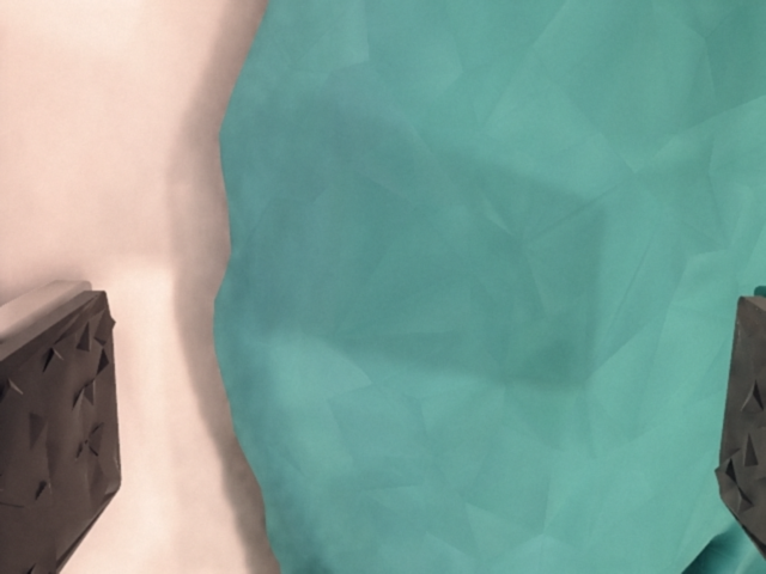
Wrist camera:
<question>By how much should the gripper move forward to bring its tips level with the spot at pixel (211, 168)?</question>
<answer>0.5 inches.</answer>
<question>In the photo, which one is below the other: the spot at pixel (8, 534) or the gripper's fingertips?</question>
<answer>The spot at pixel (8, 534).</answer>
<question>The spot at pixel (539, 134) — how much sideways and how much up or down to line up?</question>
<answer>Right 0.5 inches and up 1.0 inches.</answer>
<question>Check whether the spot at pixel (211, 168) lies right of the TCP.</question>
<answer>No.</answer>
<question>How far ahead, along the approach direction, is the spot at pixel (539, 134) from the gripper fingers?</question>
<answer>0.5 inches.</answer>
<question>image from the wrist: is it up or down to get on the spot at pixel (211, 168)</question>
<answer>Up.</answer>
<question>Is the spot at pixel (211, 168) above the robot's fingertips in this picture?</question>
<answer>Yes.</answer>
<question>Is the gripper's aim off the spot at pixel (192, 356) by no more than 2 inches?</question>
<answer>Yes.</answer>
